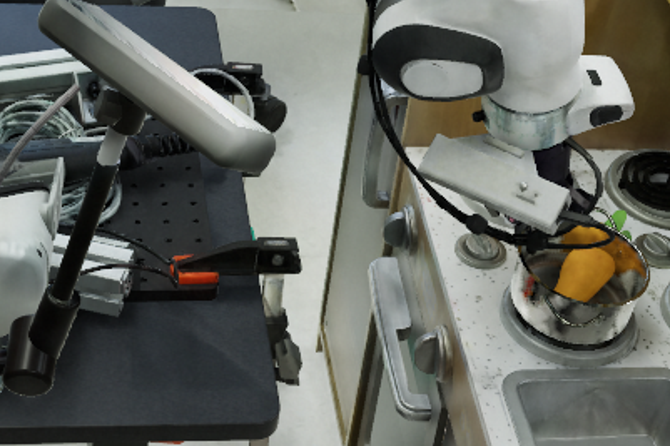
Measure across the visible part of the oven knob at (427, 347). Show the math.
Real size ≈ 4.2 cm
Opposite edges: (427, 332), (427, 373)
Size in the image = 373 - 332 = 41 px
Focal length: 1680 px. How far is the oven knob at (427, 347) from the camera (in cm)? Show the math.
Distance from the camera = focal length * real size / size in the image = 1680 * 4.2 / 41 = 172.1 cm
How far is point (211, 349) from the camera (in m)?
1.351
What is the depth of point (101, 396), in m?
1.295
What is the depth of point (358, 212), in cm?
212.3
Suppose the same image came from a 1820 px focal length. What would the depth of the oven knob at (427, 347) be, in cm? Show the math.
Distance from the camera = focal length * real size / size in the image = 1820 * 4.2 / 41 = 186.4 cm
